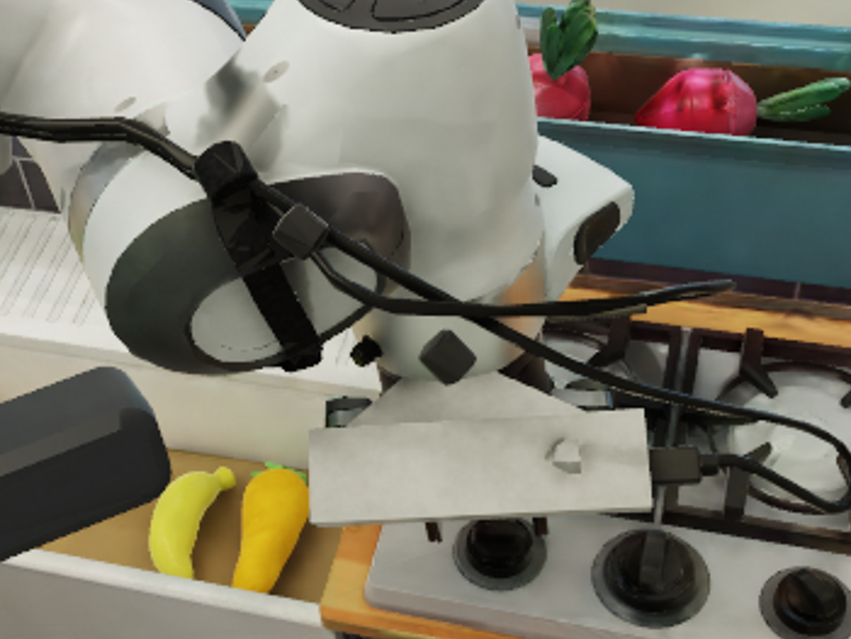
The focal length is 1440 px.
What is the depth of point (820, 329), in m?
0.87
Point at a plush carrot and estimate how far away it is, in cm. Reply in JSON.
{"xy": [271, 496], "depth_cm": 90.5}
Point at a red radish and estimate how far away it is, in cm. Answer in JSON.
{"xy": [723, 112], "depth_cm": 78.3}
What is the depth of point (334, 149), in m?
0.48
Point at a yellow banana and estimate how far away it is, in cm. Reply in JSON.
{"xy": [164, 545], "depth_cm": 89.2}
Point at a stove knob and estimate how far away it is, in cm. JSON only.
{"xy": [506, 545], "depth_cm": 76.4}
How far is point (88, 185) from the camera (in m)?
0.51
